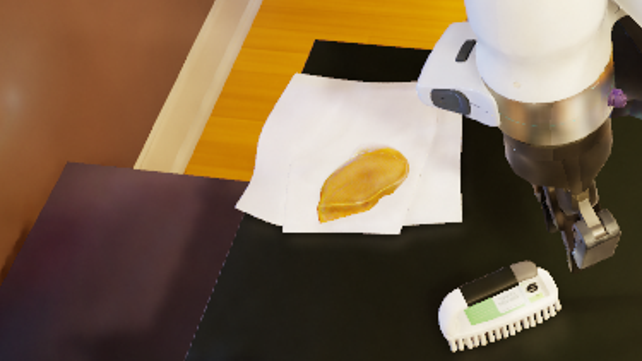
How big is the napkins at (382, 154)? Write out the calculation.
Actual size ≈ 20.3 cm
Opposite edges: (256, 152), (460, 156)
Size in the image = √((460 − 256)² + (156 − 152)²) = 204 px
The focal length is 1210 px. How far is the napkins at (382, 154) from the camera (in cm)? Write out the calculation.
Depth = focal length × actual size ÷ size in the image = 1210 × 20.3 ÷ 204 = 120.4 cm
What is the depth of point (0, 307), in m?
1.511
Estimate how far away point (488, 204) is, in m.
1.136
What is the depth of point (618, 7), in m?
0.767
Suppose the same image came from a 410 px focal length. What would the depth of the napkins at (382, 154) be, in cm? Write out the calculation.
Depth = focal length × actual size ÷ size in the image = 410 × 20.3 ÷ 204 = 40.8 cm
